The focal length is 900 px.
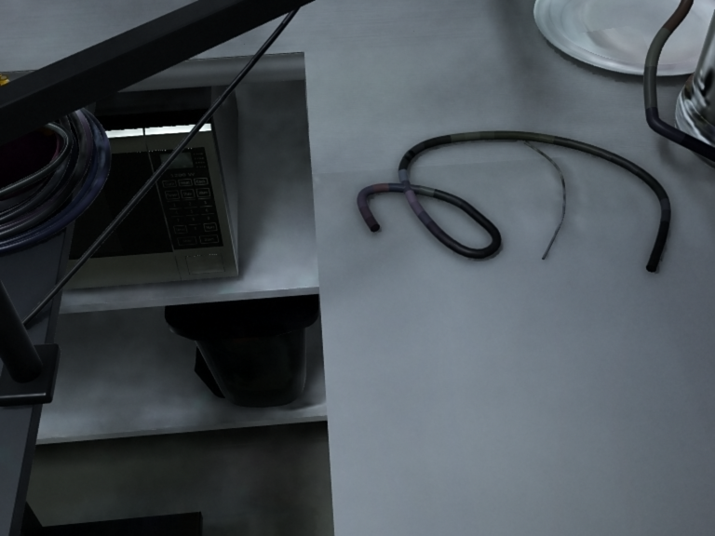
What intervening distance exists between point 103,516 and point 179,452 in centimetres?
17.8

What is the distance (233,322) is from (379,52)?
1.984ft

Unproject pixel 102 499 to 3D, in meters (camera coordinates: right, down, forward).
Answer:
(-0.470, 0.427, 1.661)

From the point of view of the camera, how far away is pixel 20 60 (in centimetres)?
102.2

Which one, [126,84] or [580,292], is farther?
[580,292]

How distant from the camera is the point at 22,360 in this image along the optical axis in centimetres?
64.9

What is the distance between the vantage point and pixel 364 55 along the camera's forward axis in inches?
39.96

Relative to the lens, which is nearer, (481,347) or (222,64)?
(481,347)

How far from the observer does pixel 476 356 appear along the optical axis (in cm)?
73.4

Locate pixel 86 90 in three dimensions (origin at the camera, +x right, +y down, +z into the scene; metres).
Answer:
(-0.166, -0.109, 0.551)

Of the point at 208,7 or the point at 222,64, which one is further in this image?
the point at 222,64

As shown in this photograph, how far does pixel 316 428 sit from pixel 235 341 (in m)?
0.34

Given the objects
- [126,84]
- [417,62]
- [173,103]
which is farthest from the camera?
[173,103]

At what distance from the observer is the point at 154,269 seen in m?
1.34

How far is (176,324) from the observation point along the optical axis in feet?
4.82

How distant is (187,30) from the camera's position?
575 mm

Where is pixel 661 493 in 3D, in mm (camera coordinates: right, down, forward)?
(219, 163, 650)

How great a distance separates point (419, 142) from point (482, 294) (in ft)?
0.65

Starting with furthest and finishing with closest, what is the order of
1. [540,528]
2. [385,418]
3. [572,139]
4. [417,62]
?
[417,62] > [572,139] > [385,418] > [540,528]

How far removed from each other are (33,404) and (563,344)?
41.7cm

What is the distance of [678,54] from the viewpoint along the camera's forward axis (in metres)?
1.00

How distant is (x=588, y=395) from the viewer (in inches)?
27.85

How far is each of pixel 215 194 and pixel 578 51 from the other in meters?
0.53
